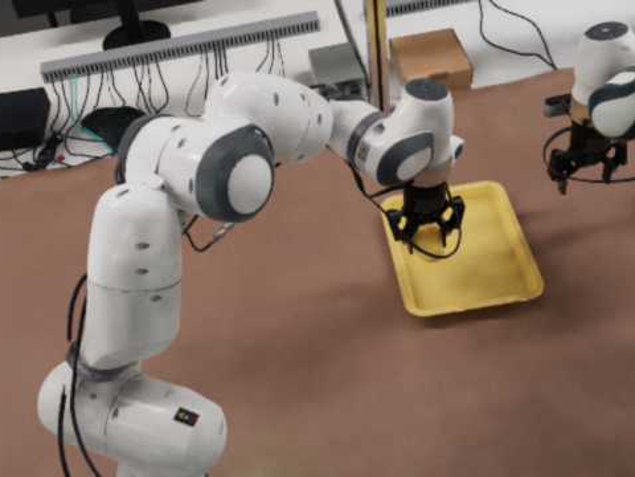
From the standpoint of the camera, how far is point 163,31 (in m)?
2.396

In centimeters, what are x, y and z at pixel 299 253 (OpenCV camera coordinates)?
(-3.7, 3.2, 171.3)

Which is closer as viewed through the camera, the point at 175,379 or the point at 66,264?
the point at 175,379

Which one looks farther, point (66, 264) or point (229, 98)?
point (66, 264)

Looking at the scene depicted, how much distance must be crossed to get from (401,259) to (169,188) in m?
0.767

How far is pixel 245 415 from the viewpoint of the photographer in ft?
4.765

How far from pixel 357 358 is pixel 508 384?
273 mm

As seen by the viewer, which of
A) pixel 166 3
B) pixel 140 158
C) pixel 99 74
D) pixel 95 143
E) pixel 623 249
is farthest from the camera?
pixel 166 3

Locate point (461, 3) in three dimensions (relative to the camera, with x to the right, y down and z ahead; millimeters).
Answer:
(410, -670, 2344)

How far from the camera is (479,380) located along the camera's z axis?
1.451 metres

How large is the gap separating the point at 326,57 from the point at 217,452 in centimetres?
133.0

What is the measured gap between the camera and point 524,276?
159.5 cm

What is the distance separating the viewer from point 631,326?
149.8 centimetres

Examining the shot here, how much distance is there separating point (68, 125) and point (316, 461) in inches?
47.30

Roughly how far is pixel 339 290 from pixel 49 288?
0.610 m

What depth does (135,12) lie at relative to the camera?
2311mm

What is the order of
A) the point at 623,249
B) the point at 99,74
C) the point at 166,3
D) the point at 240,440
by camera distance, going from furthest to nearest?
the point at 166,3 → the point at 99,74 → the point at 623,249 → the point at 240,440

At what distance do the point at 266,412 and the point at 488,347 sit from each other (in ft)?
1.377

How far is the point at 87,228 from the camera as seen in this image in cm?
183.4

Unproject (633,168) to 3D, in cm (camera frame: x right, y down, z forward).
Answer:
(68.7, -15.1, 178.6)

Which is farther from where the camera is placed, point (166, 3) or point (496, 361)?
point (166, 3)

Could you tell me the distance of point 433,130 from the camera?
50.44 inches

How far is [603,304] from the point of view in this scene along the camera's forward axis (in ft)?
5.053
